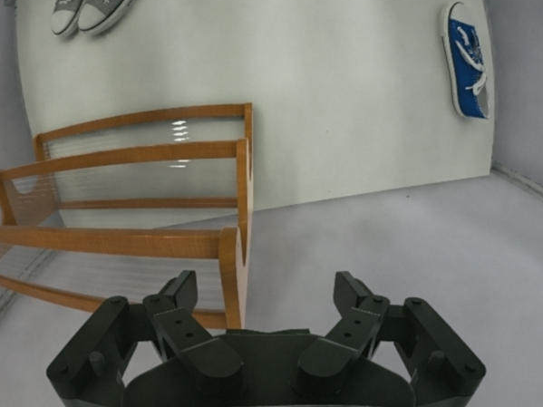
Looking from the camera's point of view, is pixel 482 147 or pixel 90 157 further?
pixel 482 147

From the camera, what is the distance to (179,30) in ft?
1.094

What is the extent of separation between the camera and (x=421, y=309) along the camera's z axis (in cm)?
8.6

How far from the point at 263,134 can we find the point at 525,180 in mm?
619

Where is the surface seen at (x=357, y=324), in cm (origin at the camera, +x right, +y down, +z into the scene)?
(2.9, 4.1, 7.3)

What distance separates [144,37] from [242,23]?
0.582 ft

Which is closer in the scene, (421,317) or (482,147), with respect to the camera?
(421,317)

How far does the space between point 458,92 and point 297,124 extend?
341mm

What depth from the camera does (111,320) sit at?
0.073 meters

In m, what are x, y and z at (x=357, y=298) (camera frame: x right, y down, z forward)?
(0.041, 0.045, 0.106)

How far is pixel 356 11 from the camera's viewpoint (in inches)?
12.84

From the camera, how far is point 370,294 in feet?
0.378

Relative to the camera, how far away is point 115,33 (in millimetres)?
320

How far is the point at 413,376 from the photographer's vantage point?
0.059m

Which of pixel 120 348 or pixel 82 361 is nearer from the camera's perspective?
pixel 82 361

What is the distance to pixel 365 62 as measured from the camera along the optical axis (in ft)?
1.207

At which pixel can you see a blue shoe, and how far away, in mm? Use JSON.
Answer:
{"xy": [464, 96], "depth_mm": 346}

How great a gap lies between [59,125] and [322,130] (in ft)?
1.820
